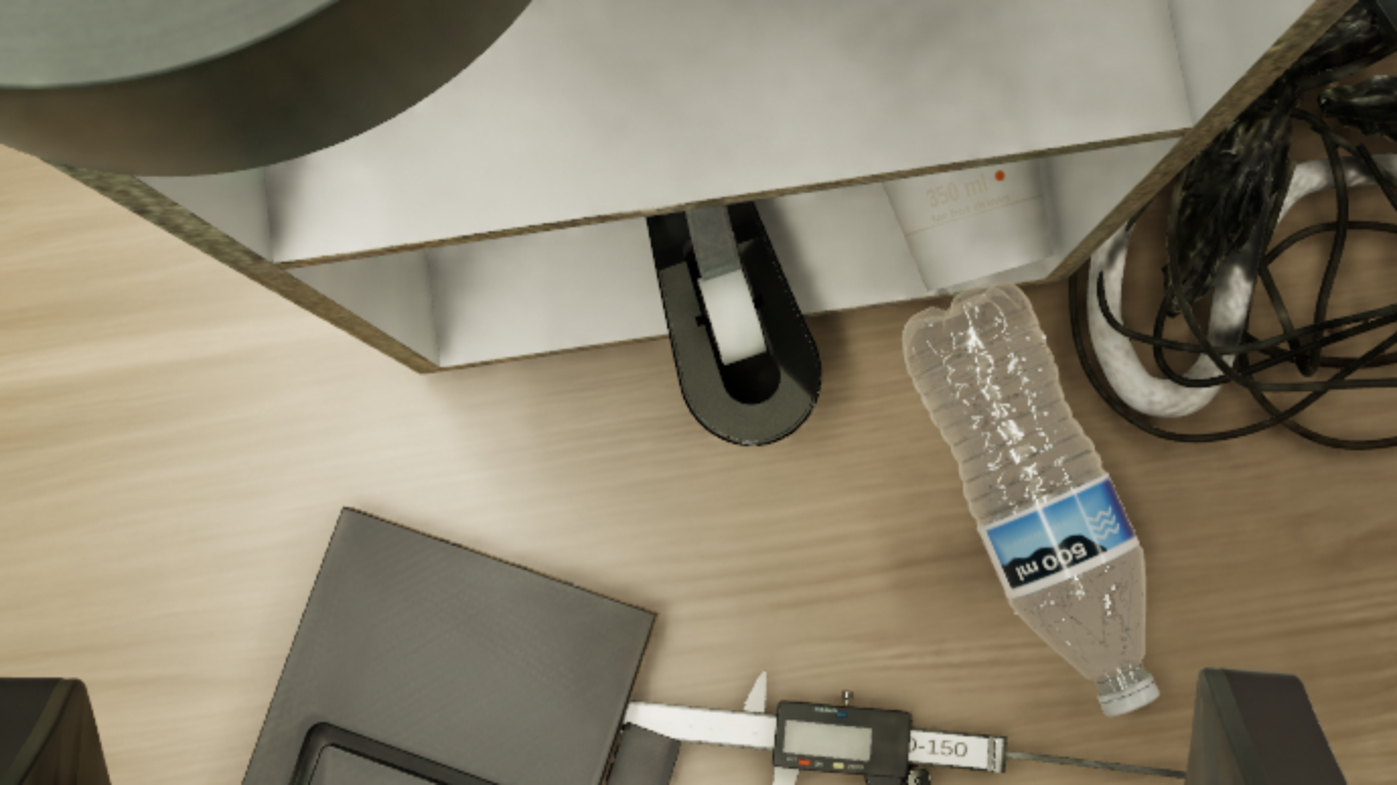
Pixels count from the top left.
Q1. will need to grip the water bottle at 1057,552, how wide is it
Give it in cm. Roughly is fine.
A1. About 6 cm, judging by the image.

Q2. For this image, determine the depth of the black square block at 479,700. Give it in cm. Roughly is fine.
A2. It's about 82 cm away.

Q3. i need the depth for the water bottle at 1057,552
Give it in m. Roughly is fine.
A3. The camera is 0.79 m from the water bottle at 1057,552.

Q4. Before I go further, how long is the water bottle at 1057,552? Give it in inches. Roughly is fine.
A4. It's 7 in long.

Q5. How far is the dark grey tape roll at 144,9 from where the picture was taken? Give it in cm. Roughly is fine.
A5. Its depth is about 21 cm.

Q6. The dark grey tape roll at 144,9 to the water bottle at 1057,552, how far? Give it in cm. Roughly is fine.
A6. Estimated: 64 cm.

